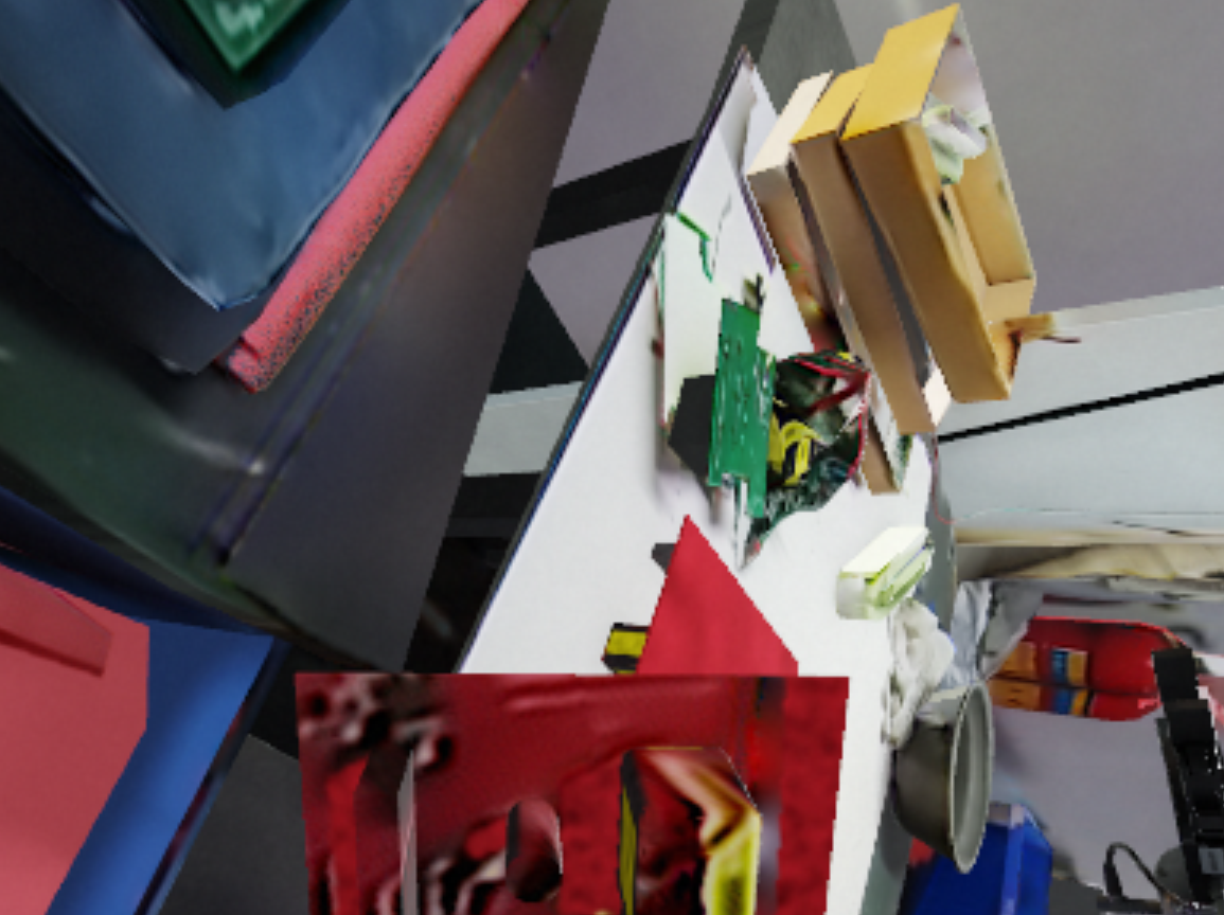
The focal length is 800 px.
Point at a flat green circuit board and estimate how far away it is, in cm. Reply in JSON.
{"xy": [726, 411], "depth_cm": 43.4}
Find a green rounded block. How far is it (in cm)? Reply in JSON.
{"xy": [863, 589], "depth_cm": 64.9}
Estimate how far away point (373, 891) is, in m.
0.165
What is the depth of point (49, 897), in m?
0.464
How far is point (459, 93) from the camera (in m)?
0.456
